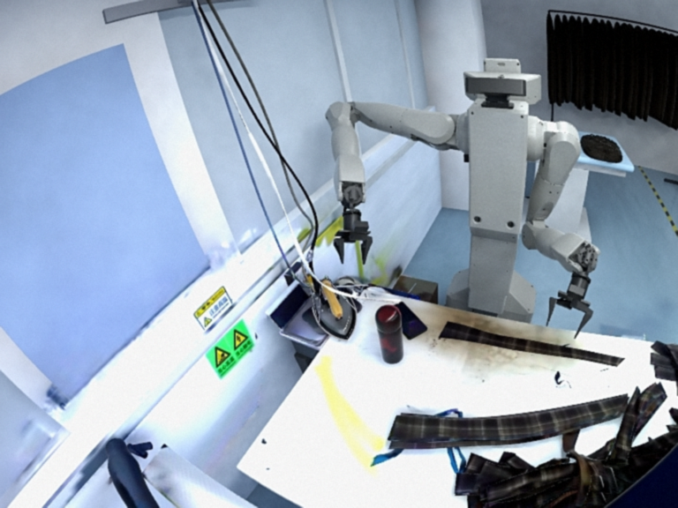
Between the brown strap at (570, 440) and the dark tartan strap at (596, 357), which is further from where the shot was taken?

The dark tartan strap, by depth.

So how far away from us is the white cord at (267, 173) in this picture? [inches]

About 33.2in.

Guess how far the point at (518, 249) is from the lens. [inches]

93.1in from the camera.

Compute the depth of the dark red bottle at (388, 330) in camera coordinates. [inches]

Looks like 33.2in.

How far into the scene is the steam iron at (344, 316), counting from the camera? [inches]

42.7in.

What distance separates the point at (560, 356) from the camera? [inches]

It's 31.5in away.

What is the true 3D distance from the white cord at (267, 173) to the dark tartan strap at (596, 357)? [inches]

I'd say 43.9in.

